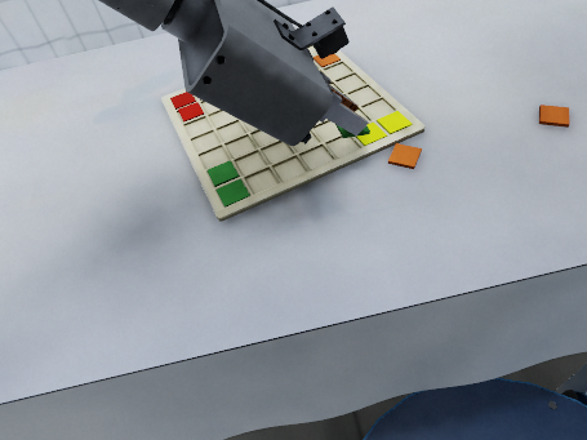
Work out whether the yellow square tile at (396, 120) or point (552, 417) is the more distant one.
point (552, 417)
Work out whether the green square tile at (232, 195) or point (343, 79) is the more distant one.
point (343, 79)
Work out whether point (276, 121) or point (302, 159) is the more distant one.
point (302, 159)
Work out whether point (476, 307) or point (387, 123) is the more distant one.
point (387, 123)
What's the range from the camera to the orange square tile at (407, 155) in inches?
15.6 in
